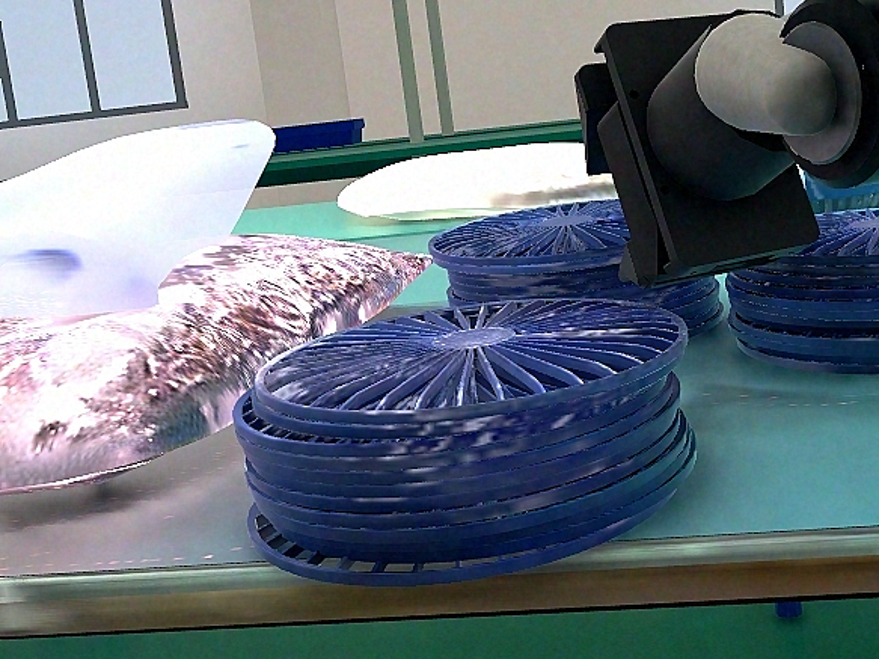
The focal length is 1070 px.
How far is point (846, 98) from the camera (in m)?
0.299
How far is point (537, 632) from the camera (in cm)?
168.7
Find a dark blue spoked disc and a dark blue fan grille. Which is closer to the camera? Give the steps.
Dark blue spoked disc: pixel (370, 368), depth: about 34.0 cm
Dark blue fan grille: pixel (842, 229), depth: about 50.6 cm
Compare the depths: 34.0 < 50.6
Closer to the camera: dark blue spoked disc
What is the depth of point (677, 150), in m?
0.392
